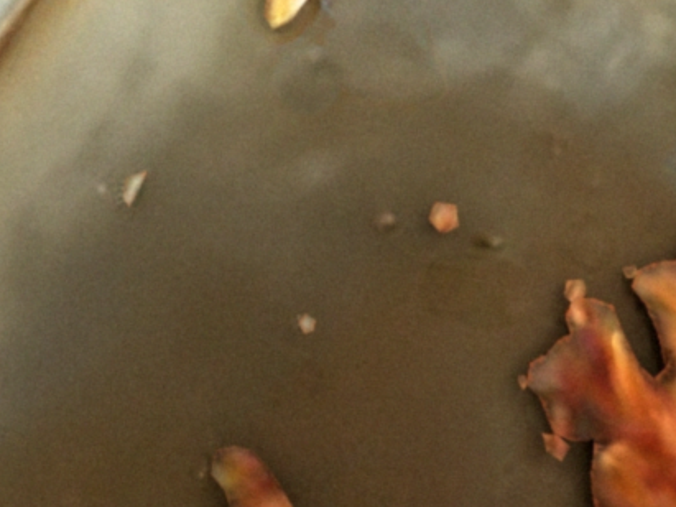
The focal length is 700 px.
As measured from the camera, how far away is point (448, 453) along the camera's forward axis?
0.482 ft

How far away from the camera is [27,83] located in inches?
5.64

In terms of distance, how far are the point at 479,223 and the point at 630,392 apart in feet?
0.145

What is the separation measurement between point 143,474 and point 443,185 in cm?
8.6

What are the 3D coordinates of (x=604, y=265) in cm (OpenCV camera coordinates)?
(5.6, 0.2, 15.4)

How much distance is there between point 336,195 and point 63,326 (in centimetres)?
6.3

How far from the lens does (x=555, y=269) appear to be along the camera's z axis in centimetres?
15.3

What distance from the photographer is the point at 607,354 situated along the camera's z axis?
0.483 ft

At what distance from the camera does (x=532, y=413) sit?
0.150m

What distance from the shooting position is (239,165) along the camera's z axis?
0.147 m

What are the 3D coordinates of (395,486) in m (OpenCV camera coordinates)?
(0.011, 0.047, 0.145)

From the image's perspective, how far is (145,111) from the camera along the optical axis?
5.73 inches

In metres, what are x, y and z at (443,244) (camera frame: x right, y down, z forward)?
(0.022, -0.002, 0.151)

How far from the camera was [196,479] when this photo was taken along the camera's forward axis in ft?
0.460

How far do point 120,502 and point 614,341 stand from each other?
0.344 feet

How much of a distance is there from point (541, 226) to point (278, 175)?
5.7 cm

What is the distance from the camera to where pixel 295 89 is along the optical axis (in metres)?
0.150

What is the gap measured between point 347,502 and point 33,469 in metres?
0.063
